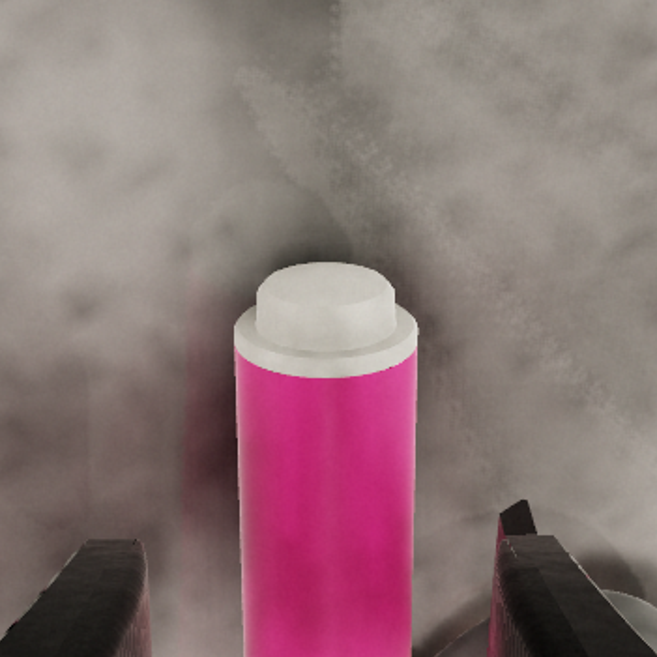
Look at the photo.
the surface at [394, 219] depth value: 12.2 cm.
the pink pen at pixel [309, 601] depth value: 11.7 cm.
the surface at [306, 126] depth value: 11.5 cm.
